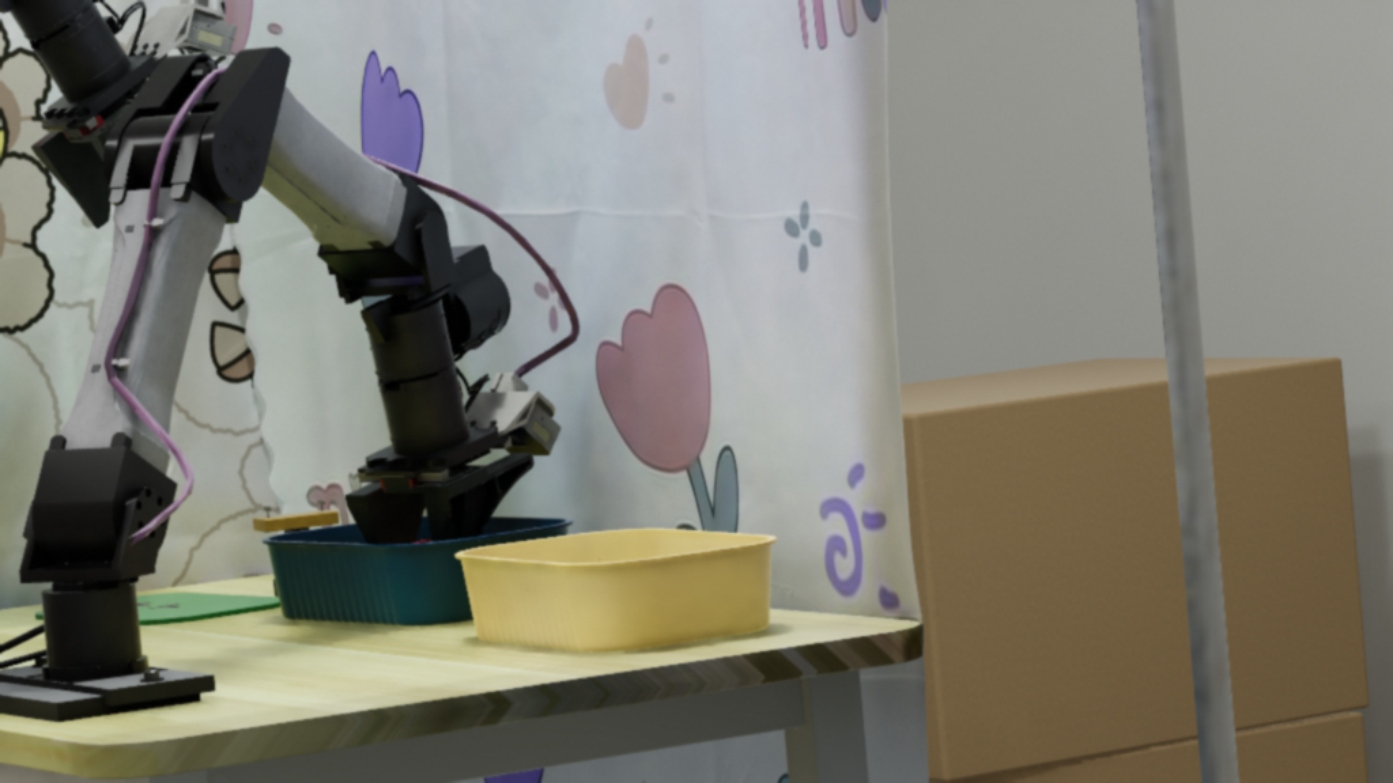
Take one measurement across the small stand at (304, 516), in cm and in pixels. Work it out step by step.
Physical size ≈ 6.5 cm
Opposite edges: (253, 523), (337, 512)
Size in the image = √((337 − 253)² + (523 − 512)²) = 85 px
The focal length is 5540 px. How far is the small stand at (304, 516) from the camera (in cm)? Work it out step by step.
Depth = focal length × physical size ÷ size in the image = 5540 × 6.5 ÷ 85 = 423.6 cm
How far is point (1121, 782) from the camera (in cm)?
571.2
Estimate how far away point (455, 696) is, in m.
3.49
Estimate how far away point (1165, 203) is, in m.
3.70
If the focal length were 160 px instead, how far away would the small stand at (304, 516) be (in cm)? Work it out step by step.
Depth = focal length × physical size ÷ size in the image = 160 × 6.5 ÷ 85 = 12.2 cm
